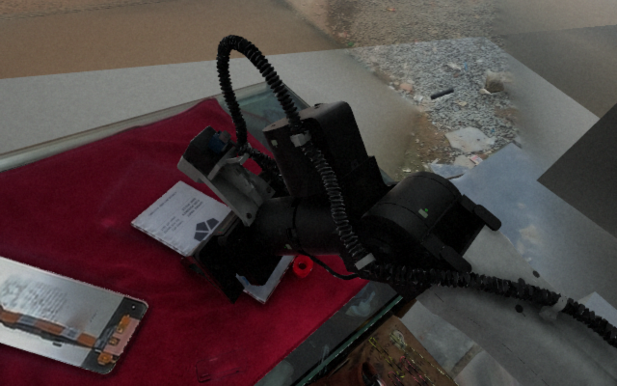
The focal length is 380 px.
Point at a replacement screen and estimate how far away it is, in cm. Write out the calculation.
Pixel: (39, 305)
Edge pixels: (50, 357), (75, 279)
Apparent size = √((75 - 50)² + (357 - 279)²) = 82 px
Real size ≈ 7.4 cm
Depth = focal length · real size / apparent size = 380 · 7.4 / 82 = 34.3 cm
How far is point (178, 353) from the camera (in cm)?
35.7
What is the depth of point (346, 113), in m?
0.28
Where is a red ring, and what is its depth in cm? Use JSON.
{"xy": [299, 271], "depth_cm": 43.3}
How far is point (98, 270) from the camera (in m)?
0.39
